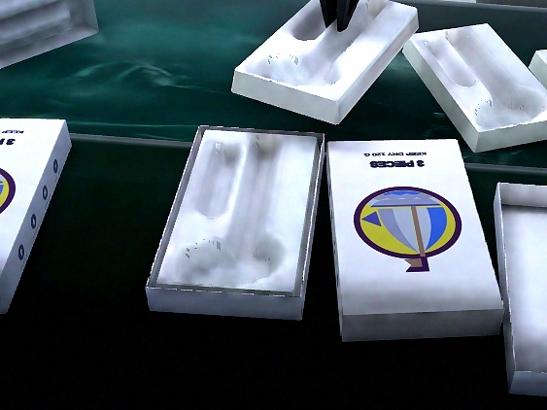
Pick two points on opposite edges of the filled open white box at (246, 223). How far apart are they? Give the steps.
Actual size ≈ 11.2 cm
Edge pixels: (170, 213), (313, 232)
Size in the image = √((313 - 170)² + (232 - 213)²) = 144 px
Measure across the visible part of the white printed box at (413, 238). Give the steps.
Actual size ≈ 11.2 cm
Edge pixels: (333, 245), (483, 232)
Size in the image = √((483 - 333)² + (245 - 232)²) = 151 px
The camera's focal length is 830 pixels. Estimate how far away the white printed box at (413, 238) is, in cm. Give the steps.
Distance = focal length × actual size / size in the image = 830 × 11.2 / 151 = 61.6 cm
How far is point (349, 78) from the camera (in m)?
0.683
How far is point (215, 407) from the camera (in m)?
0.521
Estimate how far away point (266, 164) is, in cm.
69.5
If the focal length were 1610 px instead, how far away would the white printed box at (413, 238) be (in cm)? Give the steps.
Distance = focal length × actual size / size in the image = 1610 × 11.2 / 151 = 119.4 cm
